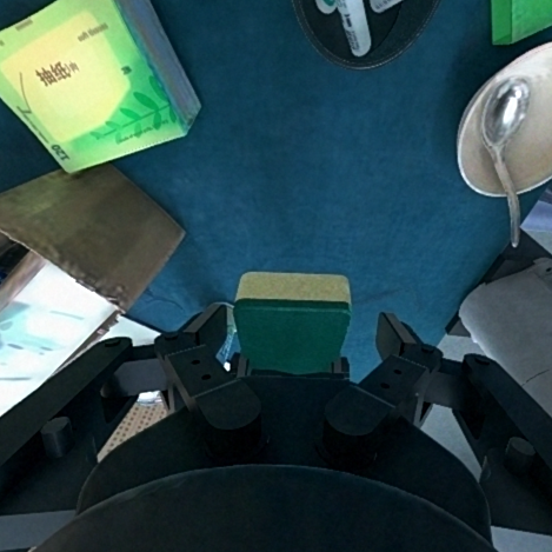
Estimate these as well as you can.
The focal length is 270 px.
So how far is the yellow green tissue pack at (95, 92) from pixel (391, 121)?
Around 26.5 centimetres.
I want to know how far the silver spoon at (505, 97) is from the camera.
Around 23.0 centimetres.
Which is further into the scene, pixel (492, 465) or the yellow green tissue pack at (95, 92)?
The yellow green tissue pack at (95, 92).
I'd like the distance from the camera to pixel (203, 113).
Around 29.0 centimetres.
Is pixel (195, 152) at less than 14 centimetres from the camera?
No.
